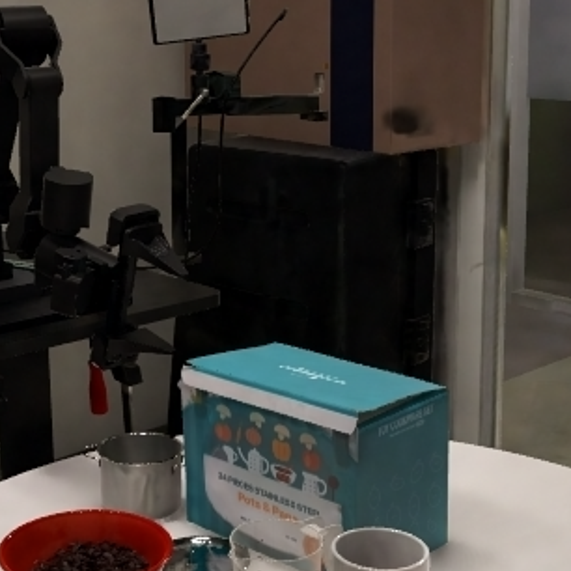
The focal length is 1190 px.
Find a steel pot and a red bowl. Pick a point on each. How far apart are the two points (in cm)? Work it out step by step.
Steel pot: at (129, 487), depth ~ 127.7 cm
Red bowl: at (155, 542), depth ~ 114.0 cm
Gap in the image plane ~ 3.4 cm
Depth gap = 127.7 - 114.0 = 13.7 cm
Straight-line distance = sqrt(gap in the image plane**2 + depth gap**2) = sqrt(3.4**2 + 13.7**2) = 14.1 cm
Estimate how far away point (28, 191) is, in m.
1.425
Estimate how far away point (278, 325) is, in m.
2.757
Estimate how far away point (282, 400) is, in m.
1.163
